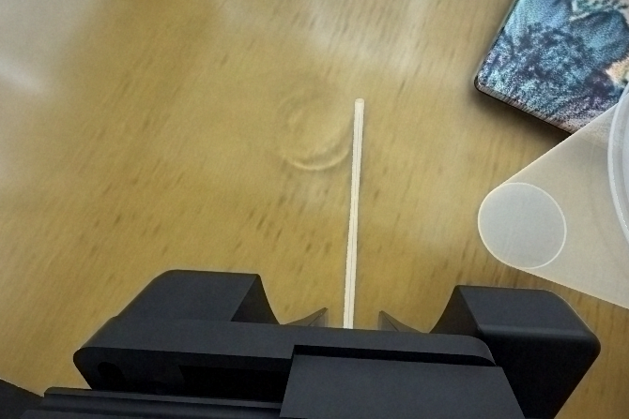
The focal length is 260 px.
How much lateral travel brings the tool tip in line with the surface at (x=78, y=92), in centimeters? left: 22.0
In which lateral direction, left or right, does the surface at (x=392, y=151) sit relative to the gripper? right
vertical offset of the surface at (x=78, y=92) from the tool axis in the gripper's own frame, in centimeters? up: 11.1
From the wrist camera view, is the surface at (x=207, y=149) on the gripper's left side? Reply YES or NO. YES.
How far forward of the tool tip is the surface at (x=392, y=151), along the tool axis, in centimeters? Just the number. 8.3
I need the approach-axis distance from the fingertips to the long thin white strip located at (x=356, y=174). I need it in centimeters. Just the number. 6.5
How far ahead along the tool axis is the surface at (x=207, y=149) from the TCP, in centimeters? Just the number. 8.0
